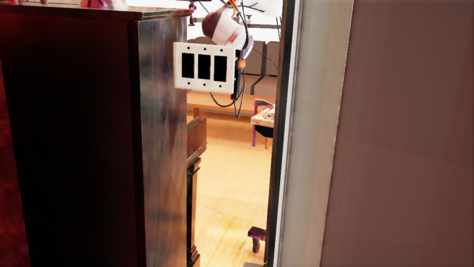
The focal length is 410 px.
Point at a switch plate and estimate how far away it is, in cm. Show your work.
Position in the image: (196, 58)
Edges: (173, 65), (234, 70)
Size in pixels = √((234 - 173)² + (70 - 65)²) = 61 px
True size ≈ 17.3 cm
Depth = focal length · true size / size in pixels = 410 · 17.3 / 61 = 116.3 cm
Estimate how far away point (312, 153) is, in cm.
104.1
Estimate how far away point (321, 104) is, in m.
0.997
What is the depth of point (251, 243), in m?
2.361
